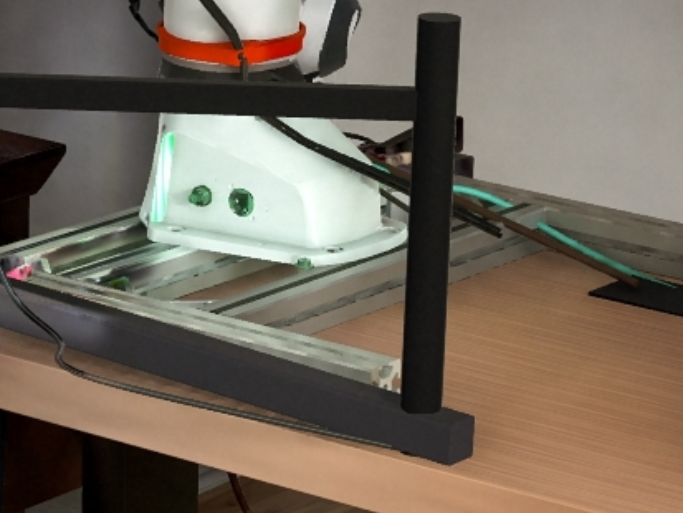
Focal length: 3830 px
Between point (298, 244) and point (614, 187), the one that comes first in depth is point (298, 244).
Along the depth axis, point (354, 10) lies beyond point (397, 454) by 81cm.
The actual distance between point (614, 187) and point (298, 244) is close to 154cm.
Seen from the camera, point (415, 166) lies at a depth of 266cm.
